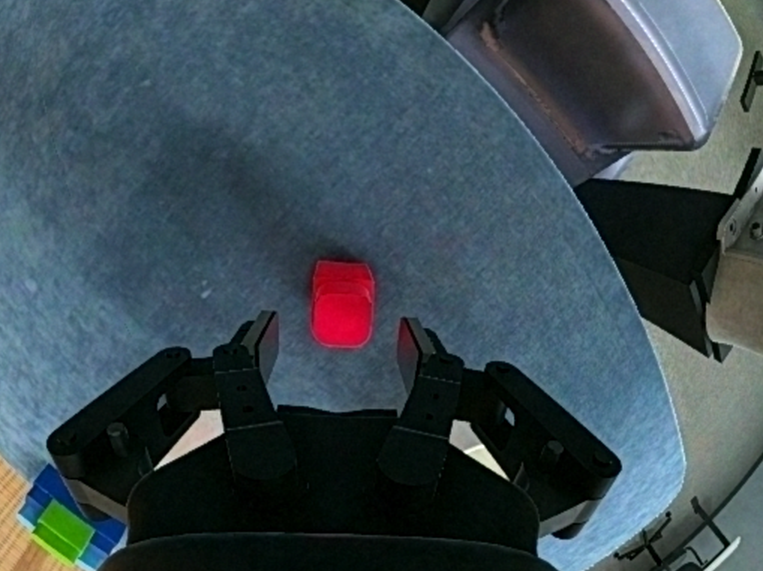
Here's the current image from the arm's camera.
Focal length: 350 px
### What's the horizontal offset of the spot at pixel x=24, y=342 from the tool tip in this view? No need to be exact. Spell it out.
thirty-one centimetres left

### On the wrist camera, does the arm need to shift up or down to be pointed dead at the spot at pixel x=24, y=342?
down

### Should you shift left or right to be lined up with the spot at pixel x=38, y=45?
left

### Tell me how to nudge the arm so it's aiming right at the red block at x=353, y=301. No need to be exact. Spell it out.
one centimetre right and one centimetre up

### Tell me how much farther the gripper must advance to line up with the red block at x=353, y=301. No need to be exact. Spell it out.
two centimetres

